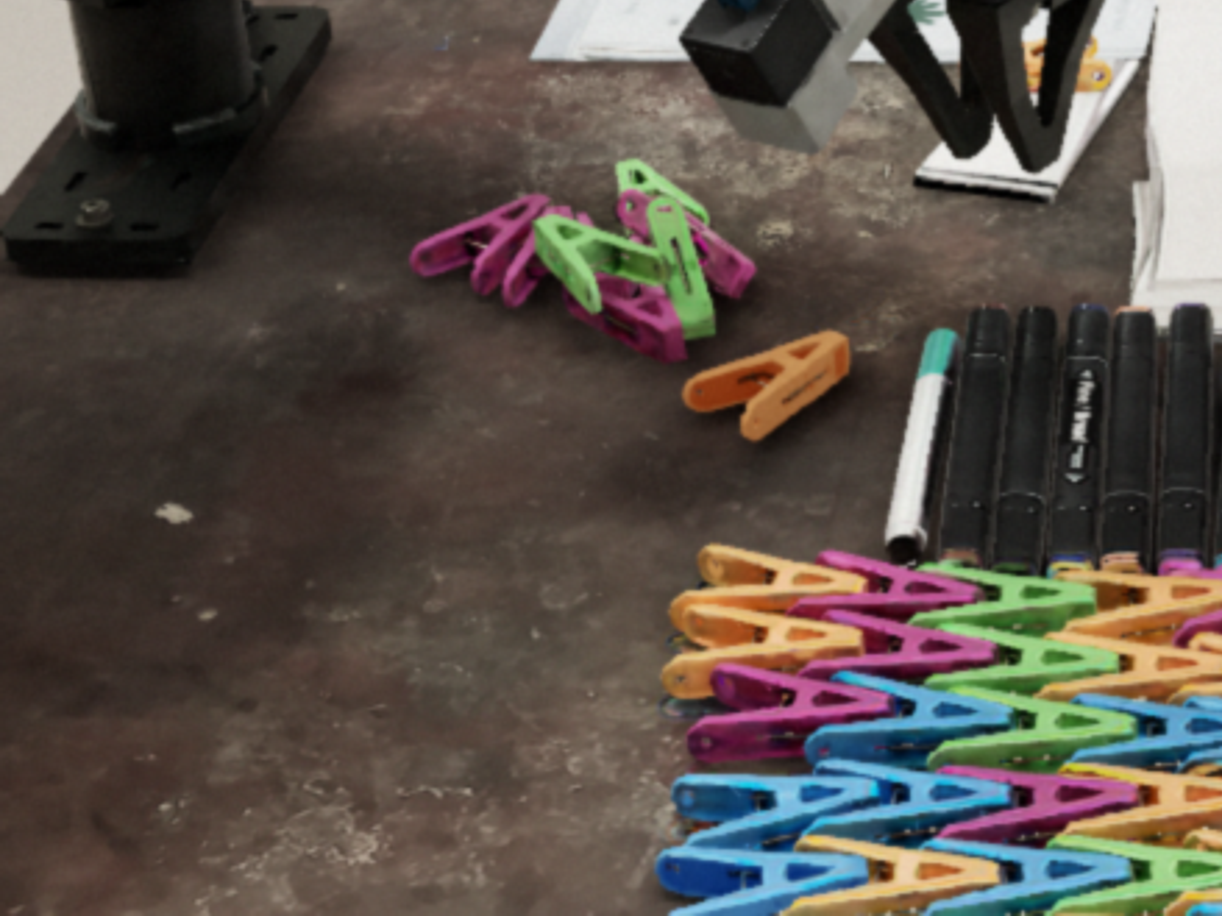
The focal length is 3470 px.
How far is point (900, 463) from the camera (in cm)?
106.4
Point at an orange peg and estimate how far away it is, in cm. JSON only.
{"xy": [739, 572], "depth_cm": 102.0}
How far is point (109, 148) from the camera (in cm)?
127.8
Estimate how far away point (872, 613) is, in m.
0.990
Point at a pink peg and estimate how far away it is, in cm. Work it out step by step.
Location: (775, 711)
Edge pixels: (785, 757), (799, 677)
Span in the image = √((799 − 785)² + (757 − 677)²) = 81 px
Actual span ≈ 2.3 cm
Depth = focal length × actual span / span in the image = 3470 × 2.3 / 81 = 98.5 cm
